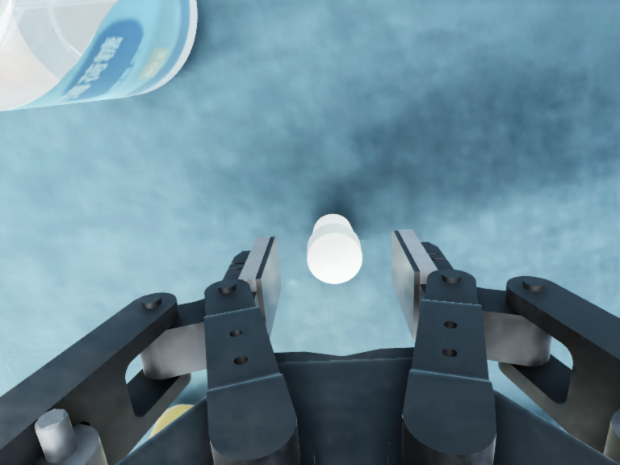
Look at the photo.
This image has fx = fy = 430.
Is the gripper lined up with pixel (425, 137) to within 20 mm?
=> no
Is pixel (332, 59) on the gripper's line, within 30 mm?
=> no
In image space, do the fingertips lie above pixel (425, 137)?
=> no
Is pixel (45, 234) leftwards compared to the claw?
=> yes
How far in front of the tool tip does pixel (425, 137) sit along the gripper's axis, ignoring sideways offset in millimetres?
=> 34 mm
